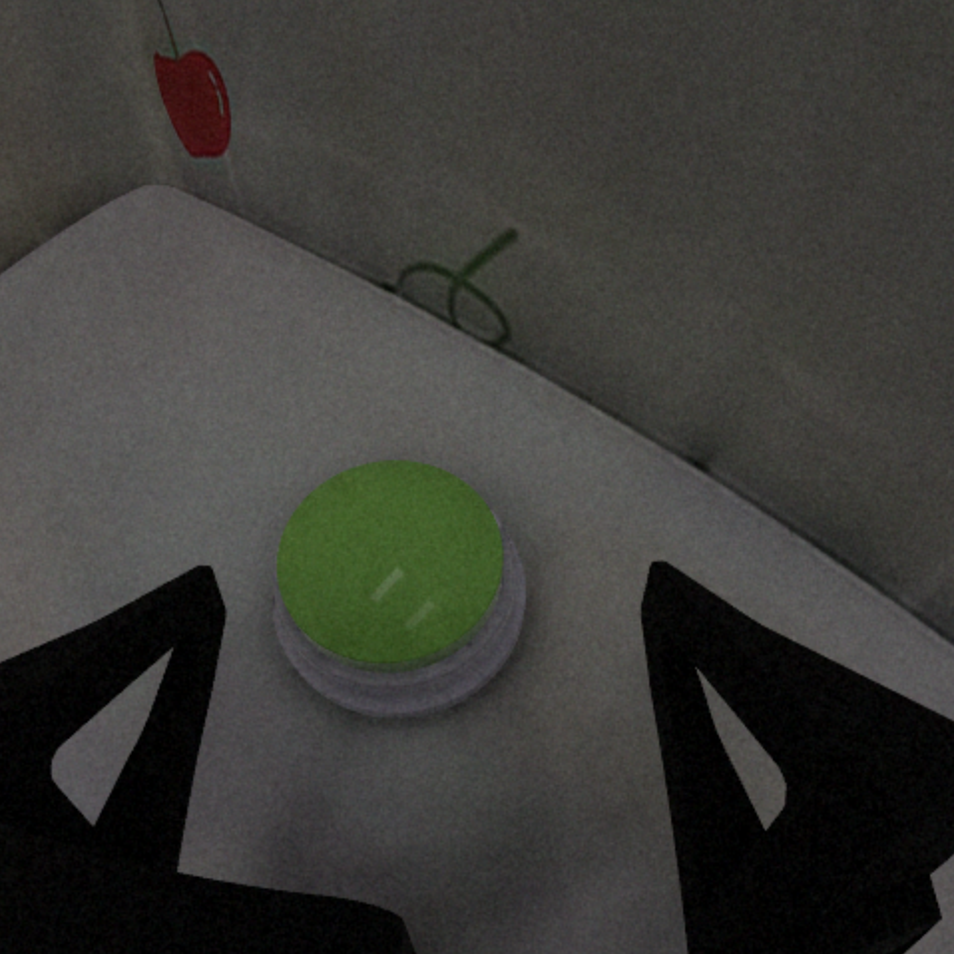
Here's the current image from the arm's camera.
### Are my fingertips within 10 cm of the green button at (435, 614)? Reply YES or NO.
YES

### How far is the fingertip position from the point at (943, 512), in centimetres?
Around 18.4 cm

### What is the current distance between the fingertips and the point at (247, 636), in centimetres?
Around 11.3 cm

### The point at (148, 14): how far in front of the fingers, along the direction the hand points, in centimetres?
Around 28.9 cm

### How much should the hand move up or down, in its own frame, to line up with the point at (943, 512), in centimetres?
1.8 cm down

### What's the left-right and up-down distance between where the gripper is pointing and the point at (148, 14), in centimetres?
19.6 cm to the left, 19.3 cm up

